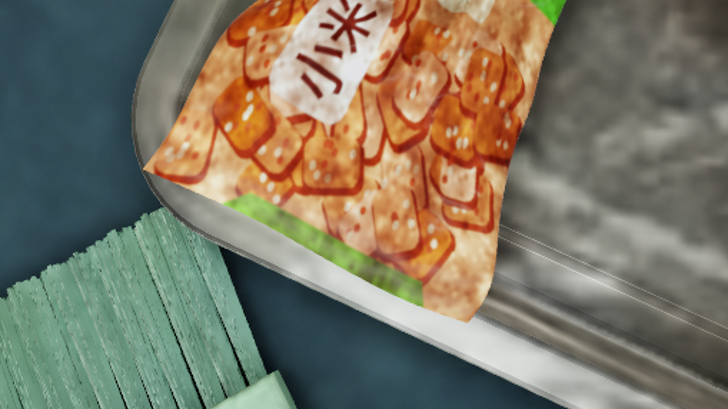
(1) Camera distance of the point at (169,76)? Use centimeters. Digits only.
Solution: 25.8
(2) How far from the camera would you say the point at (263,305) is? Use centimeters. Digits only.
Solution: 27.2
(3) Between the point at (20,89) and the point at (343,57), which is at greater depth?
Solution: point at (20,89)
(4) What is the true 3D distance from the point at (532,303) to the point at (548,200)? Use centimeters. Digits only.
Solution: 3.1
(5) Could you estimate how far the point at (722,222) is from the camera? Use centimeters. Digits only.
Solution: 26.3
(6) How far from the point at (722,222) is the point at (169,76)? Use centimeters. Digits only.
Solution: 16.8
